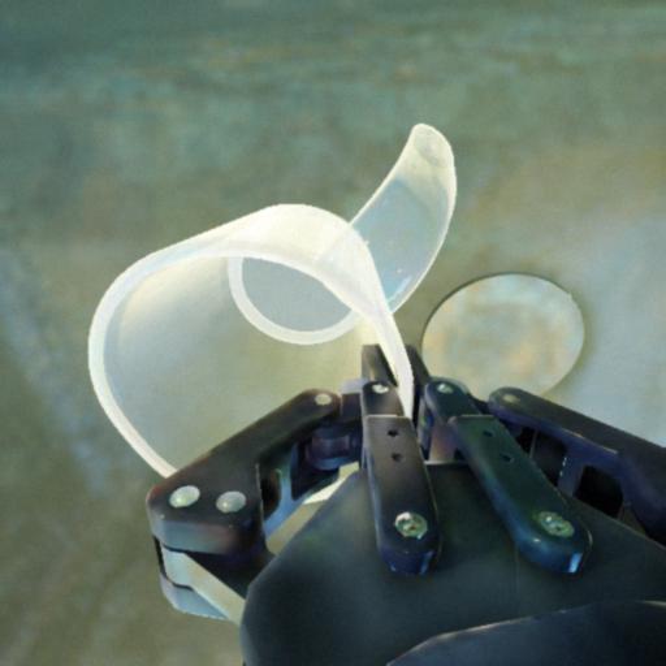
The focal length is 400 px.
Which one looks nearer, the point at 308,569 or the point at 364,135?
the point at 308,569

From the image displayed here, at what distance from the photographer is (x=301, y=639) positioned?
0.059 metres

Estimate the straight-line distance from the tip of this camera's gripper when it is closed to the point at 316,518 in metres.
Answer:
0.097

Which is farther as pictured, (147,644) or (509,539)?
(147,644)

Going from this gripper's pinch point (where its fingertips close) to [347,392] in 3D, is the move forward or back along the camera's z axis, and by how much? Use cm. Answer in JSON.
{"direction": "back", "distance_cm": 3.8}

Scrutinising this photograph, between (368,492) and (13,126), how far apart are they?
307 millimetres

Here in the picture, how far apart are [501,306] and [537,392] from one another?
0.081 m

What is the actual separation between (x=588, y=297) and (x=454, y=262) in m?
0.094

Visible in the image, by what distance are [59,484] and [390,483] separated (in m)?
0.382

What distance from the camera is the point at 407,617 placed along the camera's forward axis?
0.062 metres

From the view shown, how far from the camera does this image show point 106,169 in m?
0.258

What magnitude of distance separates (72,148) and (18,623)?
1.133ft

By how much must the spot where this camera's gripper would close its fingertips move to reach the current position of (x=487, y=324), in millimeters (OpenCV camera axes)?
(85, -20, 113)

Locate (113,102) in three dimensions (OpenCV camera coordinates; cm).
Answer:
(-12.8, -13.5, 23.6)

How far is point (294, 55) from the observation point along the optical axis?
212 millimetres

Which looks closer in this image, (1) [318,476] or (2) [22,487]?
(1) [318,476]

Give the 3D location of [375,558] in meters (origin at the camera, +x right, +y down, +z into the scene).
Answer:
(0.007, 0.040, 0.071)

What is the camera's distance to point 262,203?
0.261m

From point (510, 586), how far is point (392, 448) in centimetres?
3.3

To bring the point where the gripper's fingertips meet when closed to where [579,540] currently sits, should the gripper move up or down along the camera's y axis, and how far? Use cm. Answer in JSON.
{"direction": "down", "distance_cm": 2.1}

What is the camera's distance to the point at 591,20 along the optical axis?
0.192 metres

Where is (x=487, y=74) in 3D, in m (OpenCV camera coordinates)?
(0.081, -0.136, 0.213)

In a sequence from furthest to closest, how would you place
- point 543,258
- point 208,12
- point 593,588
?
1. point 543,258
2. point 208,12
3. point 593,588

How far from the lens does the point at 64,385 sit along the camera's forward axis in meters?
0.341

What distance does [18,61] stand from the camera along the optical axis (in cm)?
21.8

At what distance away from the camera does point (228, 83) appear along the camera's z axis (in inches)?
8.87

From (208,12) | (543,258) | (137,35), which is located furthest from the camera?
(543,258)
